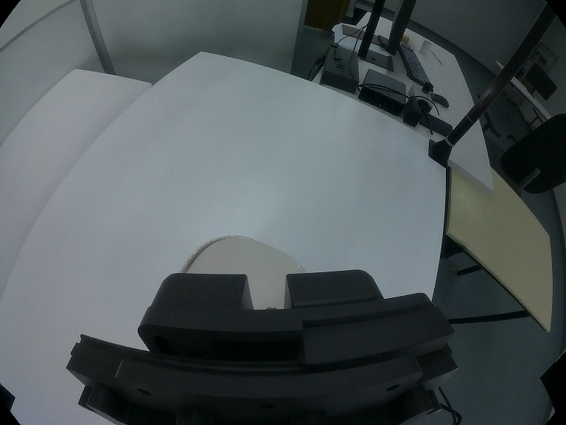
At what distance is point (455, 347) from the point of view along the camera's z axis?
0.979m

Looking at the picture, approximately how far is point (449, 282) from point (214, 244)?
4.971 ft

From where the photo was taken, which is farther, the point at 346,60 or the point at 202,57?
the point at 346,60

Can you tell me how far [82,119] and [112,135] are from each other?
182mm

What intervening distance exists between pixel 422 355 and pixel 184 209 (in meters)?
0.388

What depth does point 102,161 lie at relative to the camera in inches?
15.34

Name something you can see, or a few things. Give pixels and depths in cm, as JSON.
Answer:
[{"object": "phone", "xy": [437, 124], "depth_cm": 61.2}, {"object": "monitor", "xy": [364, 46], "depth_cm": 69.3}, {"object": "keyboard", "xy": [407, 55], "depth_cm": 83.4}, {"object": "power supply", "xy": [337, 62], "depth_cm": 60.4}, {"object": "stop button", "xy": [423, 102], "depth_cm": 60.4}]

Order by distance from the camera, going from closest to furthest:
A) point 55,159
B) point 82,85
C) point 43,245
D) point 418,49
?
point 43,245 < point 55,159 < point 82,85 < point 418,49

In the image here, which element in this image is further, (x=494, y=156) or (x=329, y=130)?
(x=494, y=156)

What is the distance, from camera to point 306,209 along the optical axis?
1.293 feet

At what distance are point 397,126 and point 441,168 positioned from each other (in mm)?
157

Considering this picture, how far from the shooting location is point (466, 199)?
0.539m

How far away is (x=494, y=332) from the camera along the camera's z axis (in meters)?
1.020

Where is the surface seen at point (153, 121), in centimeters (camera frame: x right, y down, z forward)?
(-29.5, -20.8, 44.7)

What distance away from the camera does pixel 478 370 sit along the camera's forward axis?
901 mm

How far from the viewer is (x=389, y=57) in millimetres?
796

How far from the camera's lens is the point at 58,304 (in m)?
0.258

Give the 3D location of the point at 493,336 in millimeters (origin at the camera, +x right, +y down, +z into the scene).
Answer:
(1508, 890, 1005)
